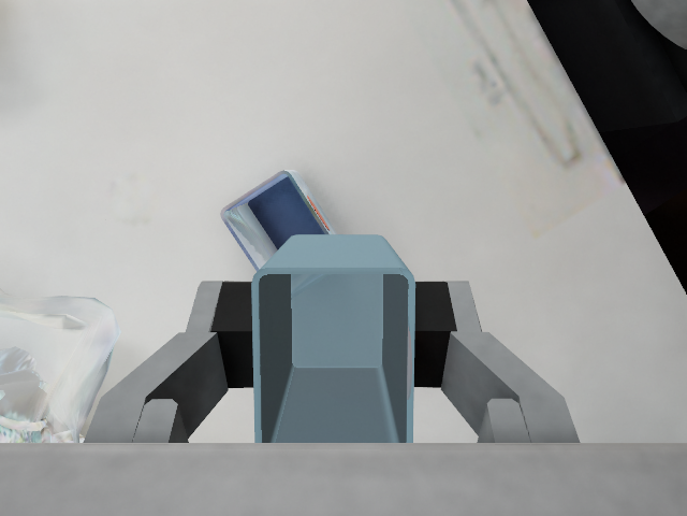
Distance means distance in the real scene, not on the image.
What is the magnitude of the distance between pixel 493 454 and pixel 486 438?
1.6 centimetres

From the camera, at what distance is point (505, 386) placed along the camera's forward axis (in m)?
0.104

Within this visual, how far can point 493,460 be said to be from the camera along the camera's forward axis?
8.4 centimetres

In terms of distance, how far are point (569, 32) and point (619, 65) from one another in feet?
0.136

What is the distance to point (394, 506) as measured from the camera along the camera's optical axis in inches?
3.07

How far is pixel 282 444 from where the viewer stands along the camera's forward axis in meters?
0.087

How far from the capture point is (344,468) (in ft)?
0.271

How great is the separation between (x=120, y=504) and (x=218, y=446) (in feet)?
0.049

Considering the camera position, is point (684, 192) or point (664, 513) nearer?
point (664, 513)

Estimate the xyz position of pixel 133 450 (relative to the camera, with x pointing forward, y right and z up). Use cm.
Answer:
(8.6, -3.1, -2.8)

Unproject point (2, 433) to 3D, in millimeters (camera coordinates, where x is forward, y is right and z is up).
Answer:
(199, -116, -60)

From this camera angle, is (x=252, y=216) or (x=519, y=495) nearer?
(x=519, y=495)

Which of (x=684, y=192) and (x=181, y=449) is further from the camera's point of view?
(x=684, y=192)

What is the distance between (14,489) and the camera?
7.9 centimetres

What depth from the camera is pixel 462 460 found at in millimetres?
84

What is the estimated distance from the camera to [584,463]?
0.083 meters

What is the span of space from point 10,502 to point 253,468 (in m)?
0.032
